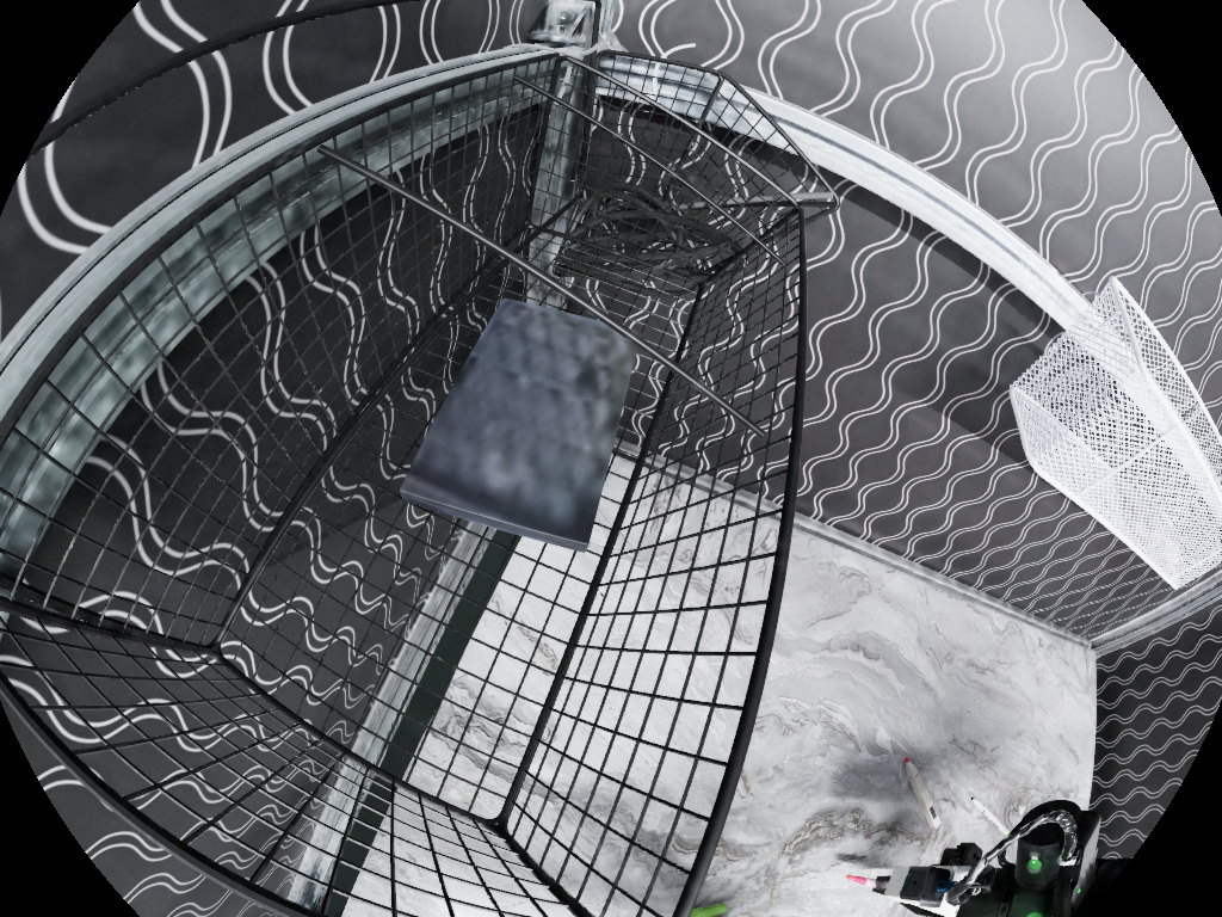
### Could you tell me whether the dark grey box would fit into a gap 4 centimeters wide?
No.

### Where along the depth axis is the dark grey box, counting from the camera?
The dark grey box sits about 16.9 centimeters away.

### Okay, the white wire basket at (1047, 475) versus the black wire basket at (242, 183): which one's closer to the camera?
The closer one is the black wire basket.

